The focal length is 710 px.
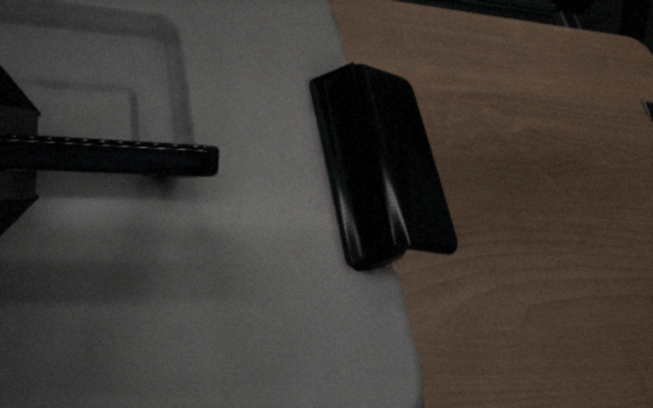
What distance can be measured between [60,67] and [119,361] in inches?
3.58

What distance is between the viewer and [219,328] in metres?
0.18

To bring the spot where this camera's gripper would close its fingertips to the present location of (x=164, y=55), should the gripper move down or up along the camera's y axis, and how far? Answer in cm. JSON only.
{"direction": "up", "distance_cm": 3.5}

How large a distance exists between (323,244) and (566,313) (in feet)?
0.86

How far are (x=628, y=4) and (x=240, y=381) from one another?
1554 mm

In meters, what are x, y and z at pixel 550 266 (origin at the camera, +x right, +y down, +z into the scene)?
(0.137, 0.039, 0.436)

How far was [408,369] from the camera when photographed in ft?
0.65

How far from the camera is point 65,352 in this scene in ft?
0.54

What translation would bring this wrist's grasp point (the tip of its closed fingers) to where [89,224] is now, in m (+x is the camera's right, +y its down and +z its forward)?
(0.017, 0.017, 0.026)

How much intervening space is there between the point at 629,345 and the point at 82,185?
0.35m

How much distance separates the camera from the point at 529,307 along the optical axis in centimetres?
41.3

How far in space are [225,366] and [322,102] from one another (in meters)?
0.09

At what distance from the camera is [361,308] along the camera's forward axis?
202 millimetres

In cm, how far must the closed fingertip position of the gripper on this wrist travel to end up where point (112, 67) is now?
6.6

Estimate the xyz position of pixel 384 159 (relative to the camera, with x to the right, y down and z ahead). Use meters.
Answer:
(0.018, -0.014, 0.216)

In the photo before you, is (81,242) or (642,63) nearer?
(81,242)

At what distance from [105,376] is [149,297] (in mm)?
23

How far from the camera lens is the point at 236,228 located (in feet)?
0.65

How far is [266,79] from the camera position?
230 millimetres

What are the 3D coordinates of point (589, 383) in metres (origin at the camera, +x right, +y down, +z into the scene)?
(0.148, 0.101, 0.399)

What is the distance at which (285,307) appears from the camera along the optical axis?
7.59 inches

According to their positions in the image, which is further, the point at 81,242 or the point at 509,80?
the point at 509,80

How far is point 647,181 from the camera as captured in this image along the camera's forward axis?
20.13 inches

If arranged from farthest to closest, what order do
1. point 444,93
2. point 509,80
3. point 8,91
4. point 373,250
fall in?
1. point 509,80
2. point 444,93
3. point 373,250
4. point 8,91

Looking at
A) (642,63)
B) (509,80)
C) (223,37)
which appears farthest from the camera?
(642,63)

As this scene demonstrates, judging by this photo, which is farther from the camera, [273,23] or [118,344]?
[273,23]
